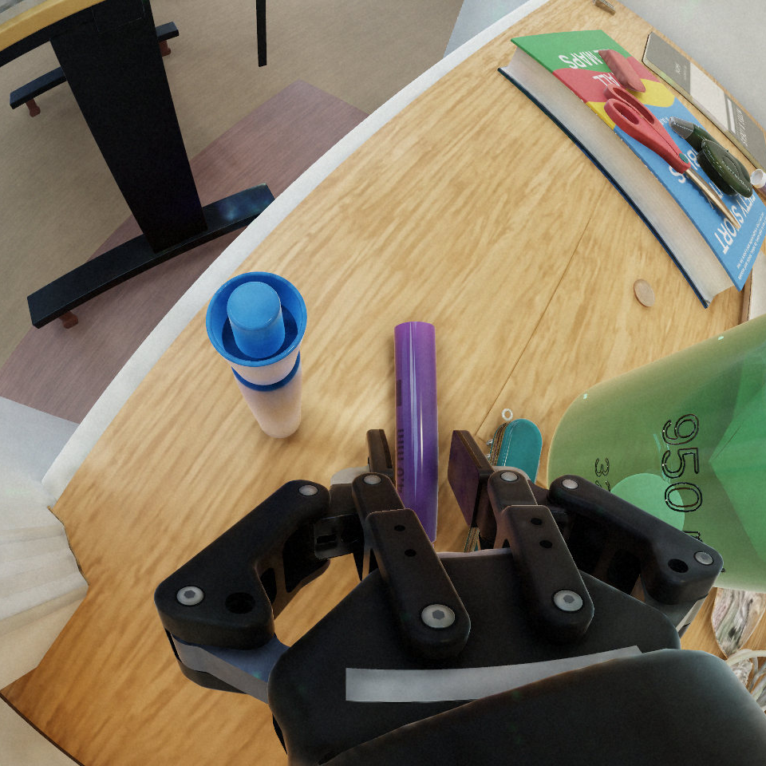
Operator: What distance separates the red scissors at column 667, row 148 from the camera? No need to be exact.
Robot: 8 inches
Operator: What two moves in the plane perpendicular to the gripper's axis would put the TCP in line with the green correction tape at column 727, row 168? No need to be exact.
Robot: right by 10 inches, then up by 7 inches
Operator: What's the z-distance of the green correction tape at column 727, row 168 from the camera? No need to be exact.
Robot: 8 inches
Operator: In the photo, does the red scissors at column 667, row 148 appear to the left of the hand? (yes/no)
Robot: no
